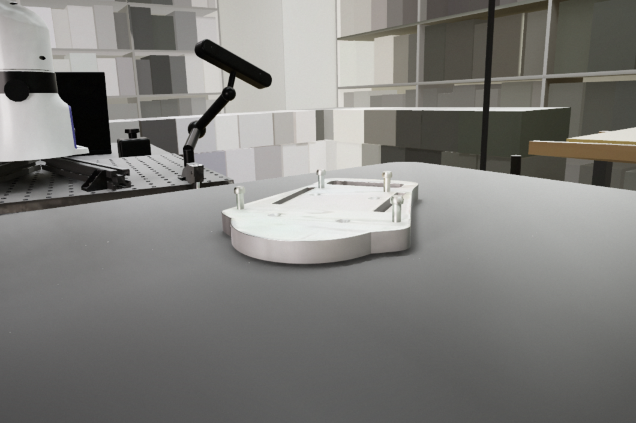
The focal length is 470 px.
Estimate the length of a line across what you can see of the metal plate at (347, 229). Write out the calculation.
Real size: about 17.9 cm
Opposite edges: (222, 216), (411, 216)
Apparent size = 411 - 222 = 189 px
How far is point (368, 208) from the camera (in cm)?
46.5
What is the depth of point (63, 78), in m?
1.280
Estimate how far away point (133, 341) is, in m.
0.266
